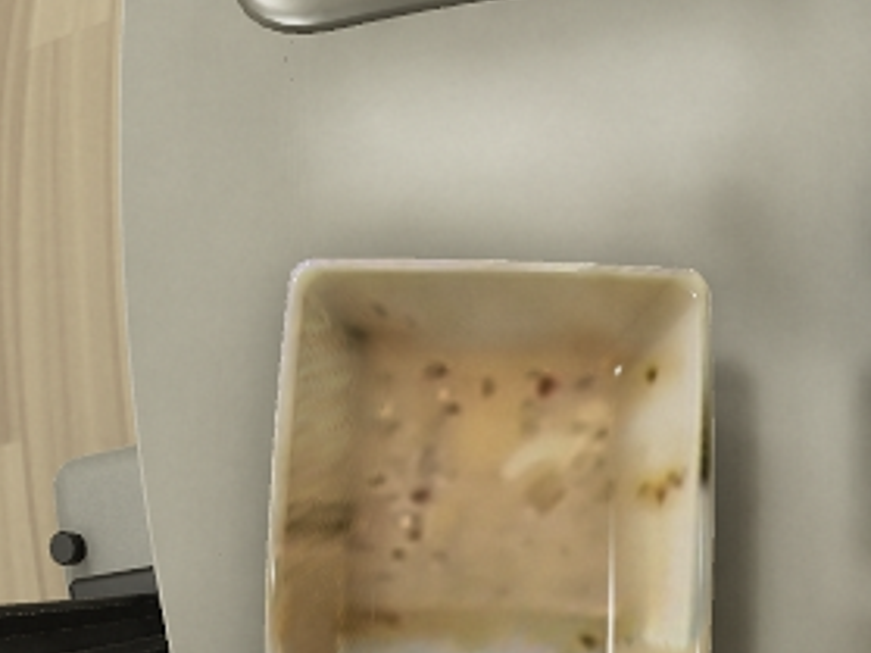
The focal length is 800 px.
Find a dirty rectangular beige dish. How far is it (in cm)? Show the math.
Pixel: (554, 542)
Edge pixels: (268, 554), (711, 566)
Apparent size = √((711 - 268)² + (566 - 554)²) = 443 px
Real size ≈ 8.2 cm
Depth = focal length × real size / apparent size = 800 × 8.2 / 443 = 14.8 cm
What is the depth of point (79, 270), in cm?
111.9
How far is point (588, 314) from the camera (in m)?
0.158
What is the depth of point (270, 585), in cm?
14.1
